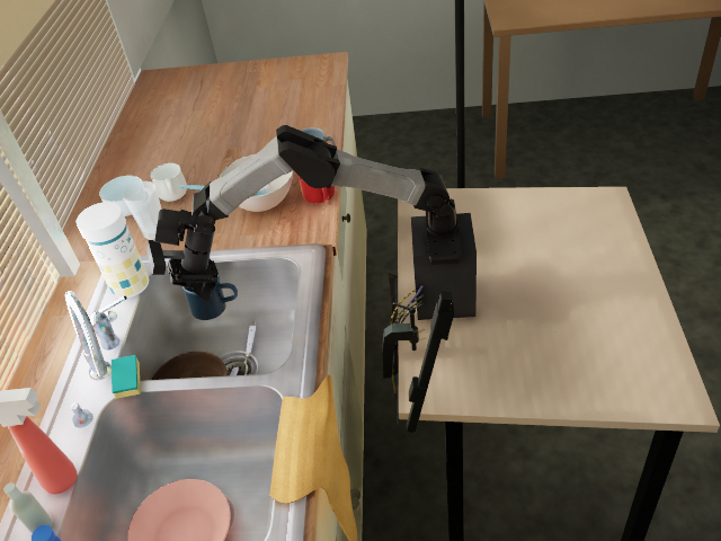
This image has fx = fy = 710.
The depth of the white container at x=121, y=274 is 1.62 m.
The estimated distance from the soap bottle at x=24, y=511 to the red spray bottle at x=45, y=451 is 0.10 m.
Looking through the camera, the soap bottle at x=24, y=511 is about 1.19 m away.
Along the camera's viewing axis, the red spray bottle at x=45, y=451 is 1.24 m out.
